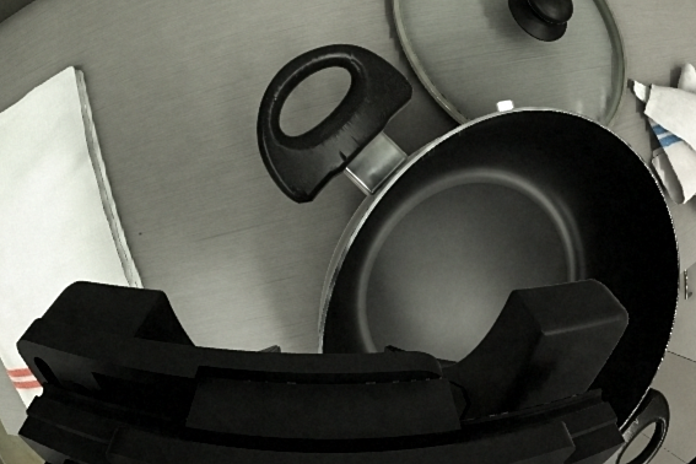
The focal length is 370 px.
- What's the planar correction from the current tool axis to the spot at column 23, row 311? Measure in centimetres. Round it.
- 28 cm left / 8 cm down.
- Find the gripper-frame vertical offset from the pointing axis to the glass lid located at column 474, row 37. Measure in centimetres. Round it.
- 13 cm up.
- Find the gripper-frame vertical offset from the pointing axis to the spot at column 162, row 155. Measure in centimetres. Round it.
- 4 cm up.
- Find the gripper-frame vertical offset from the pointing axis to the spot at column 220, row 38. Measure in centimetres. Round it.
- 13 cm up.
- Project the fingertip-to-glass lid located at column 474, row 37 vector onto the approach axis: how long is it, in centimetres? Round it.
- 17 cm.
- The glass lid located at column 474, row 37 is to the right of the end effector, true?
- Yes.
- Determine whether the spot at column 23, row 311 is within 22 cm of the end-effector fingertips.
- No.
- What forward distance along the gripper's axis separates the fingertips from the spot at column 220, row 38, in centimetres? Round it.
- 19 cm.
